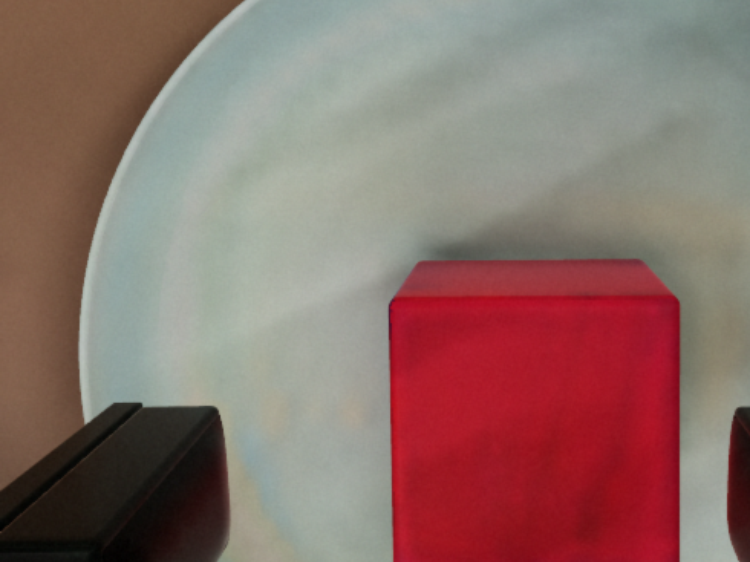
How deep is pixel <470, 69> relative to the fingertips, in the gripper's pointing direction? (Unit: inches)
Pixel <470, 69>: 3.1 inches.

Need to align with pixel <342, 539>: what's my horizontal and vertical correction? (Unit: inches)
About 1.2 inches left and 1.8 inches down.

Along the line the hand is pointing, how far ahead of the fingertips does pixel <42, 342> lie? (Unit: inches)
3.2 inches forward.

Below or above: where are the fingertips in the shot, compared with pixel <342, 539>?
The fingertips appear above pixel <342, 539> in the shot.

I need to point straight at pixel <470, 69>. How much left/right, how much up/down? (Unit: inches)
Shift 0.1 inches left and 2.2 inches up.

